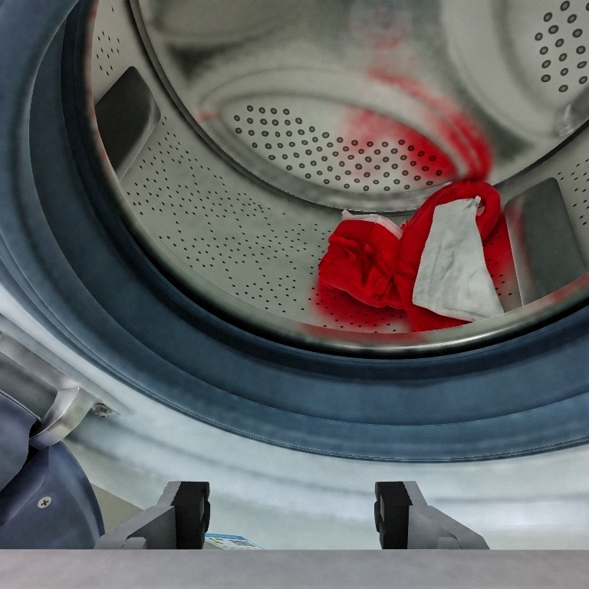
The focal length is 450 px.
[request] How much more forward travel do the fingers need to be level with the garment seen at column 442, row 264? Report lengths in centimeters. A rough figure will do. Leave out the unit.
[reply] 29
[request] Could you work out how far sideways the hand has to go to line up with the garment seen at column 442, row 264? Report lengths in centimeters. A rough figure will do.
[reply] 15 right
[request] Move the end effector until it points at pixel column 499, row 546 — how far in each direction, sideways and vertical? Report lengths in centimeters. A rough figure will do.
[reply] 16 right / 15 down
[request] What about pixel column 131, row 425, within 50 centimetres of the jaw tips?
[reply] Yes.
[request] How far do the arm's fingertips sit from pixel column 294, row 328? Report lengths in centimeters. A rough figure will do. Leave out the unit.
[reply] 21
[request] gripper pushed 40 centimetres where it points... still short of pixel column 499, row 546?
[reply] No.
